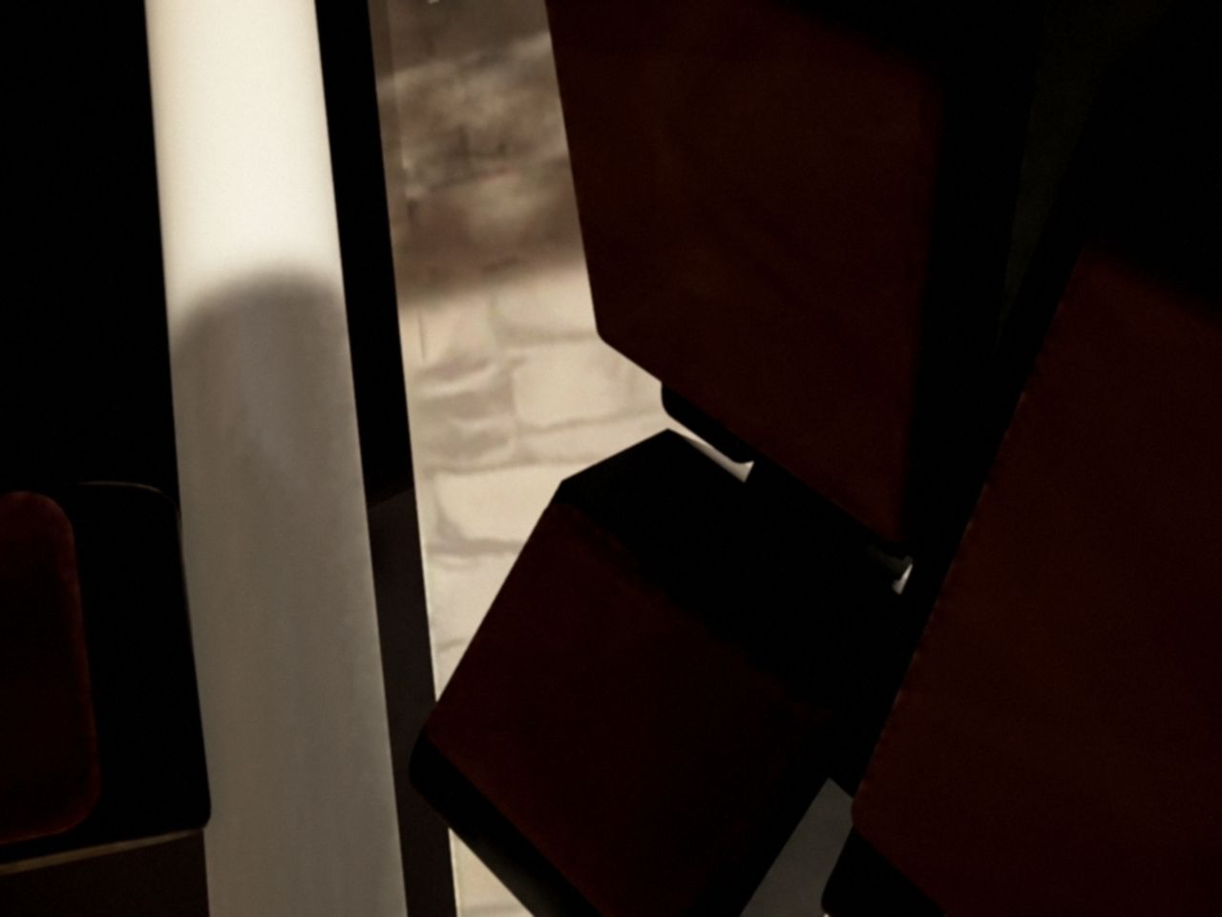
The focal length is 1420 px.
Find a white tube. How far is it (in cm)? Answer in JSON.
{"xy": [272, 712], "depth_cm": 9.6}
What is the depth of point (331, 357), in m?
0.105
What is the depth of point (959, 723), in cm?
5.3
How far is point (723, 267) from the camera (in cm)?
6.9
